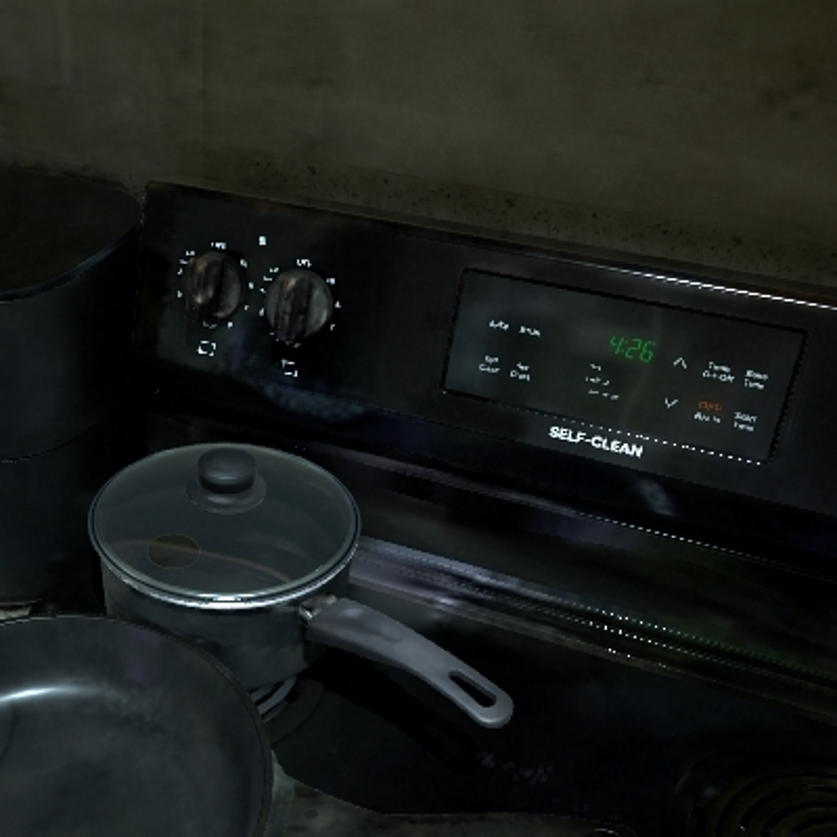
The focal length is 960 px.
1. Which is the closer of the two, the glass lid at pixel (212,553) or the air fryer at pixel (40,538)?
The glass lid
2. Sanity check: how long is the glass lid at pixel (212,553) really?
19.4 cm
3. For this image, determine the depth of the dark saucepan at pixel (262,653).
65.4 cm
